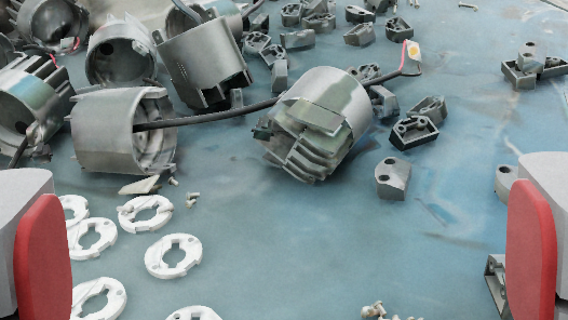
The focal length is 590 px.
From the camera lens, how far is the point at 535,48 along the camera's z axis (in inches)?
14.24

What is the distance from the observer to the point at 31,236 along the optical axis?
11.1 cm

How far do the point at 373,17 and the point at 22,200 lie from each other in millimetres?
371

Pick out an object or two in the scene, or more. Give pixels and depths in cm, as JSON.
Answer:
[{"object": "white holder ring", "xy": [187, 264], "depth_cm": 25.6}, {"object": "grey clamp block", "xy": [361, 34], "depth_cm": 41.7}, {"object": "grey cylindrical housing", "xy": [208, 70], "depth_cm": 33.7}]

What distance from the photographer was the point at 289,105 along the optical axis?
287 mm

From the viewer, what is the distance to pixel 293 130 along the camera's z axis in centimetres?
28.0

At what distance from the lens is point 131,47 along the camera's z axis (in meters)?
0.38

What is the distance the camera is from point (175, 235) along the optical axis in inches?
10.69

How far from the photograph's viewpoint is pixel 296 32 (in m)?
0.42

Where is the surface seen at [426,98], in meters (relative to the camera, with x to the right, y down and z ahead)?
(0.083, -0.036, 0.346)

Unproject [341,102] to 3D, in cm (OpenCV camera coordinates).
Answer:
(2.8, -2.8, 28.7)

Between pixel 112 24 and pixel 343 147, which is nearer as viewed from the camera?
pixel 343 147

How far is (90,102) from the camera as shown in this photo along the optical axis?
0.30 meters

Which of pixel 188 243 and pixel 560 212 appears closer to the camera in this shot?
pixel 560 212

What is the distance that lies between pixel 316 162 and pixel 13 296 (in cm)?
19.0

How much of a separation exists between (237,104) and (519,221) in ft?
0.77

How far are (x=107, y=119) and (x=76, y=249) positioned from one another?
63 millimetres

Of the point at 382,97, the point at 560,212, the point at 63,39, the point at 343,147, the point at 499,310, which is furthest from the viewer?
the point at 63,39
